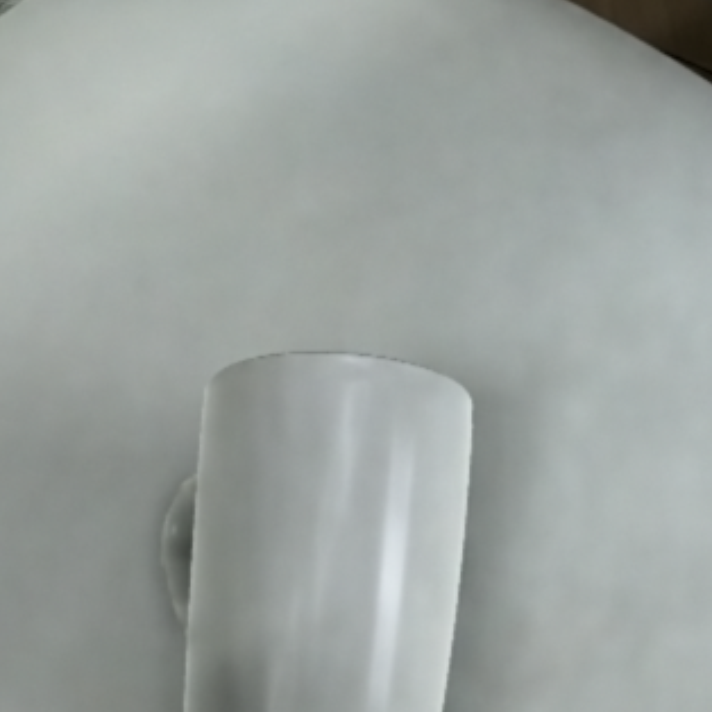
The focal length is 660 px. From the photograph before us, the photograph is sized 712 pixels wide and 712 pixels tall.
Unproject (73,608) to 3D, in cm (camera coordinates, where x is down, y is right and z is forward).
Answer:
(10.6, -11.2, 24.1)

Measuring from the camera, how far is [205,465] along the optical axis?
7.15 inches

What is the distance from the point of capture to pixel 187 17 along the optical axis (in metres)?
0.431

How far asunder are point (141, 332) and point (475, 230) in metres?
0.159

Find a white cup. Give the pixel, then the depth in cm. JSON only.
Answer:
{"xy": [343, 506], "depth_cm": 15.9}

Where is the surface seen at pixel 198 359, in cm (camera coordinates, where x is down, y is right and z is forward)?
(0.2, -6.9, 28.5)

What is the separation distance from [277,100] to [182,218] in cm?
9.2

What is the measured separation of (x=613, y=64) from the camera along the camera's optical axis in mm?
311

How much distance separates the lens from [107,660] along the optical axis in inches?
8.97

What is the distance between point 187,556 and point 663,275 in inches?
8.52

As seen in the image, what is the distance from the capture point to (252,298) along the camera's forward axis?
294 millimetres

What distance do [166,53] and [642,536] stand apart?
1.338ft

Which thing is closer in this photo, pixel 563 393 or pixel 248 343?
pixel 563 393

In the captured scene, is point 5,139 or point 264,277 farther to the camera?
point 5,139

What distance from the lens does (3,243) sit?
0.358m

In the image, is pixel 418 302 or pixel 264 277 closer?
pixel 418 302

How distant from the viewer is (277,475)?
0.535ft

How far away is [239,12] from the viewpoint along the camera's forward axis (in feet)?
1.362
